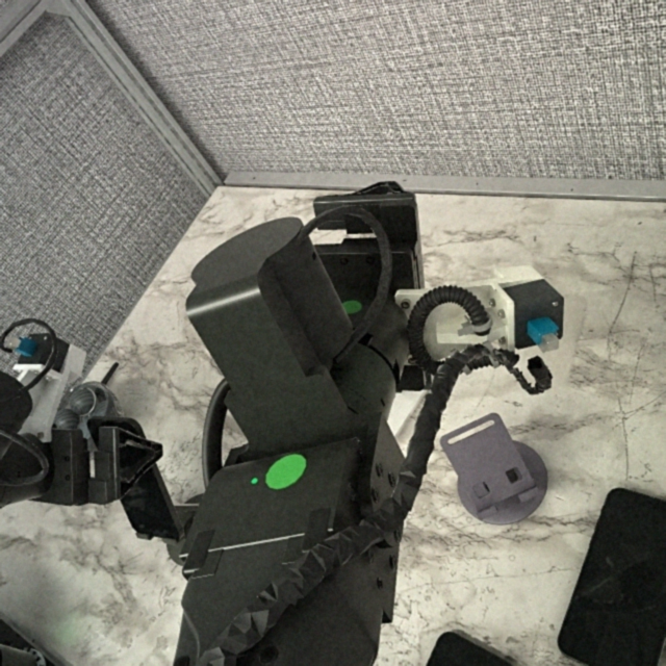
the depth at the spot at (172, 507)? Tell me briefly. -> Close to 680 millimetres.
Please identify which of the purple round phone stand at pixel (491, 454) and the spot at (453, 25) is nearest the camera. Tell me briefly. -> Going with the purple round phone stand at pixel (491, 454).
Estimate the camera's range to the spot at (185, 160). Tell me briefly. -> About 1152 millimetres from the camera.
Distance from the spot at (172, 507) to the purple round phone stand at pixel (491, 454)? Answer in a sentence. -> It comes to 325 millimetres.
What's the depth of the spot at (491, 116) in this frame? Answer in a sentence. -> I'd estimate 826 millimetres.
